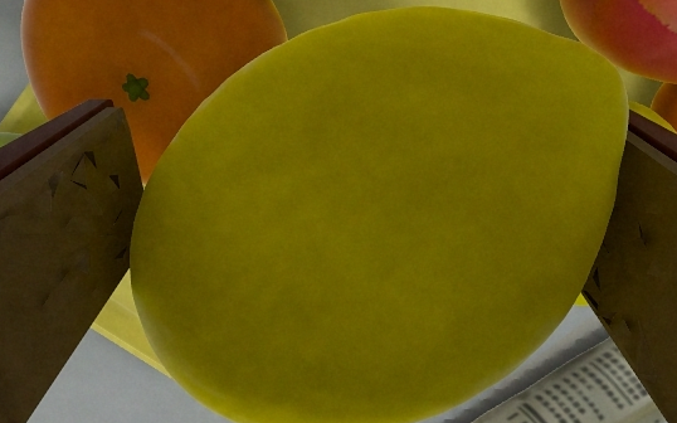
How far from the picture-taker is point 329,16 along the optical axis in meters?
0.169

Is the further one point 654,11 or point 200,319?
point 654,11

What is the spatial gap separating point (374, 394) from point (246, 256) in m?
0.021

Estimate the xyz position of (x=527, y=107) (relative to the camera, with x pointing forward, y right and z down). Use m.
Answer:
(0.045, 0.019, -0.010)

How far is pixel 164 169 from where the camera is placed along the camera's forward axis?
0.189ft

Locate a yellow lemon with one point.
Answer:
(432,169)

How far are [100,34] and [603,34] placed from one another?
13.7 centimetres

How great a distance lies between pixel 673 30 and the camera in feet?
0.389

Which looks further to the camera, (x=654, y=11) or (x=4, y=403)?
(x=654, y=11)

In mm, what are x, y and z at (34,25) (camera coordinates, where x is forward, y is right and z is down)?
(112, -76, -47)

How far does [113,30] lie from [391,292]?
102mm

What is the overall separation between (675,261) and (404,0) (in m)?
0.147

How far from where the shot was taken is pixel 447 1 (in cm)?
16.9

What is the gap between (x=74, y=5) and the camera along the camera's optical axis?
4.22 inches

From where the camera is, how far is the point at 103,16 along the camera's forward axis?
0.352 ft

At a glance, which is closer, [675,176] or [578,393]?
[675,176]

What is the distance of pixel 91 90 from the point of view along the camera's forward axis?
0.114 meters

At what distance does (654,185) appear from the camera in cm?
5.0
